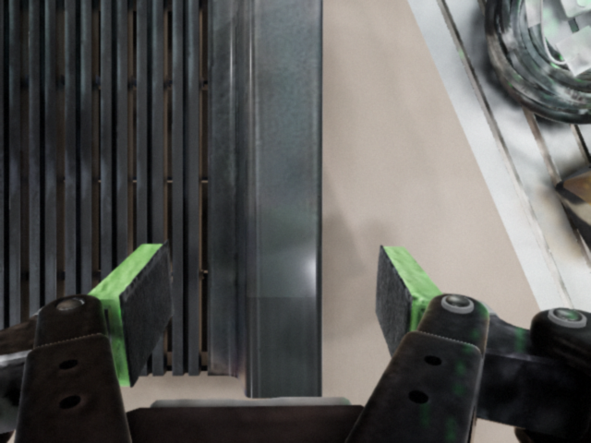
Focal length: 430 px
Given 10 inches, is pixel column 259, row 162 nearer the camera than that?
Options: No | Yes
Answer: Yes
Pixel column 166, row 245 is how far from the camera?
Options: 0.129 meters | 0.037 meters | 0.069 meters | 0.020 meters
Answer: 0.129 meters
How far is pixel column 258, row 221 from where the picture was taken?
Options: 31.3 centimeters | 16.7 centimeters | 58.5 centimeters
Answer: 16.7 centimeters
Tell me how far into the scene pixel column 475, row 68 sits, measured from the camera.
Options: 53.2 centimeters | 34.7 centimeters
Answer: 34.7 centimeters
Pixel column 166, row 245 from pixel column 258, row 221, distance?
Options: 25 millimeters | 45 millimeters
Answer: 45 millimeters
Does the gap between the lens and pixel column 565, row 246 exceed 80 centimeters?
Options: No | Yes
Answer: No
